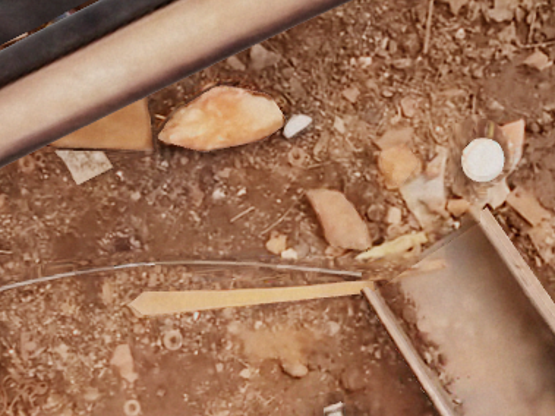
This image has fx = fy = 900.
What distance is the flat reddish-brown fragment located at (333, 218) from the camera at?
774 mm
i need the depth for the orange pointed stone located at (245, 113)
789 mm
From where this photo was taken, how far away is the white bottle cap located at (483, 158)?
741 mm
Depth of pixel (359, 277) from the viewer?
759 mm
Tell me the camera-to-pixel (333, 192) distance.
779 mm
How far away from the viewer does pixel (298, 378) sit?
752 mm
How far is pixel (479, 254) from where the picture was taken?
732 mm
